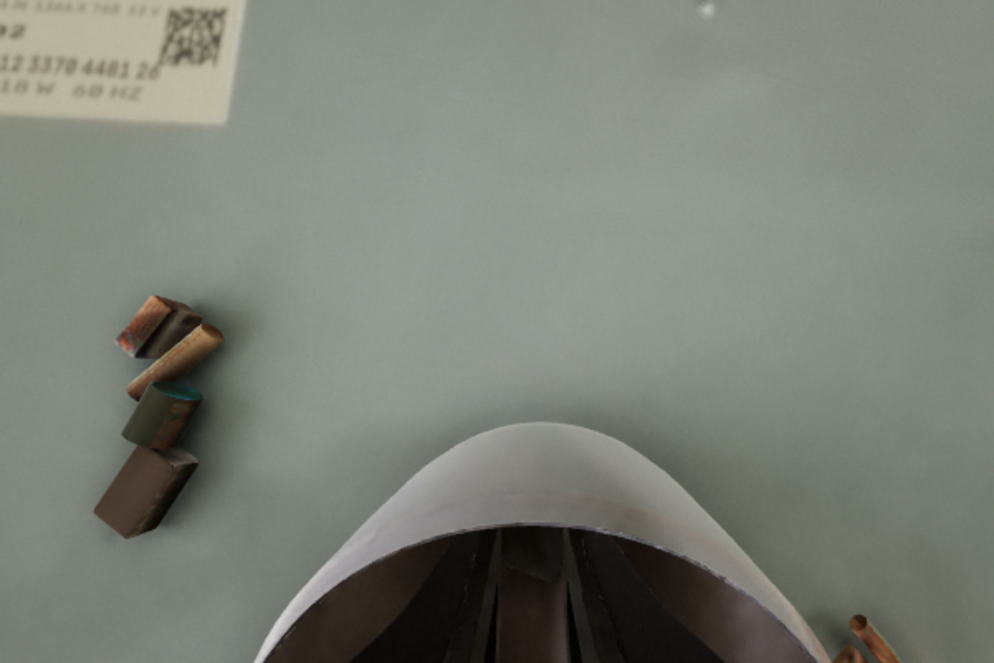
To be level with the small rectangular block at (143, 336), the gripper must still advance 0.03 m.
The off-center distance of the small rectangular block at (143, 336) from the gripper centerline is 0.10 m left.
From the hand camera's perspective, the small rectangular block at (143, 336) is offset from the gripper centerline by 0.03 m up.
